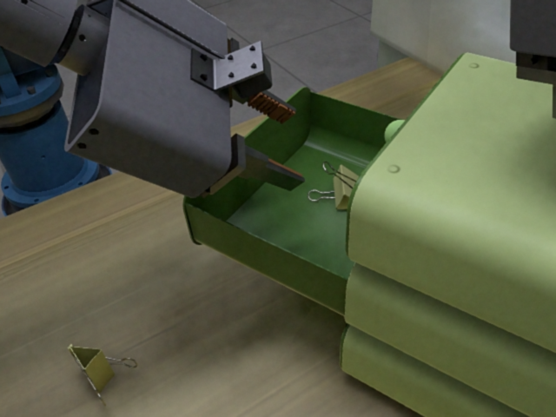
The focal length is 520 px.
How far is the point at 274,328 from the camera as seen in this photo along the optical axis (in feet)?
1.576

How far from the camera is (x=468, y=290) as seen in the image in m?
0.280

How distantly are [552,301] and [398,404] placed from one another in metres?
0.209

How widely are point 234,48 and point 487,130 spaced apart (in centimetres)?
18.6

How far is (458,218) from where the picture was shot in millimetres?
268

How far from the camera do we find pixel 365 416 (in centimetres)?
41.6

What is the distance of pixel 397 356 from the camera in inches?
14.73

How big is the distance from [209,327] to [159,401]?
80 millimetres

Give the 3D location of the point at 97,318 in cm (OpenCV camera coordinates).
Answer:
(-17.4, 10.6, 50.1)

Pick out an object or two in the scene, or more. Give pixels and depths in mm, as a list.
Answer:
- olive-yellow binder clip (94, 363): 426 mm

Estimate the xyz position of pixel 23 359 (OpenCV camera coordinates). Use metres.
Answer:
(-0.232, 0.137, 0.474)

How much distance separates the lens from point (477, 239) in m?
0.262

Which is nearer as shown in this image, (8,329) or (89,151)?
(89,151)

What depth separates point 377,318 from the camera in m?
0.348

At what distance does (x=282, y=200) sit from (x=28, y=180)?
405 millimetres

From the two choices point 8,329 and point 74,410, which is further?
point 8,329

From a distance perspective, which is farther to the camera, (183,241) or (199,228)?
(183,241)

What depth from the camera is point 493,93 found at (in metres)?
0.345
